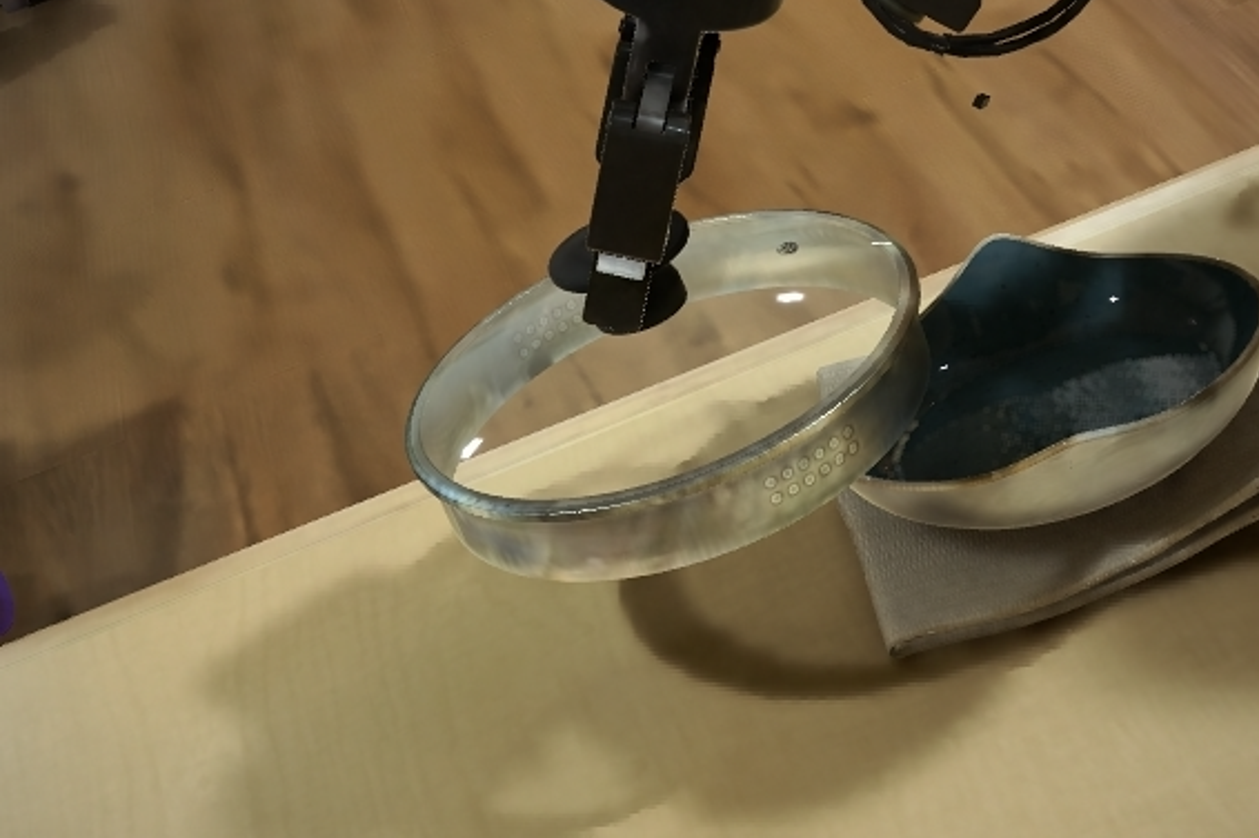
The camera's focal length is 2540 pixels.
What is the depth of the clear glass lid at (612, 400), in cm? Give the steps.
True size ≈ 20.1 cm
Opposite edges: (404, 438), (927, 344)
Apparent size = √((927 - 404)² + (438 - 344)²) = 531 px
Distance = focal length · true size / apparent size = 2540 · 20.1 / 531 = 96.1 cm
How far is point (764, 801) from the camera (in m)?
0.919
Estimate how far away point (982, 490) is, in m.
0.934
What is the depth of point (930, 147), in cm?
280.9
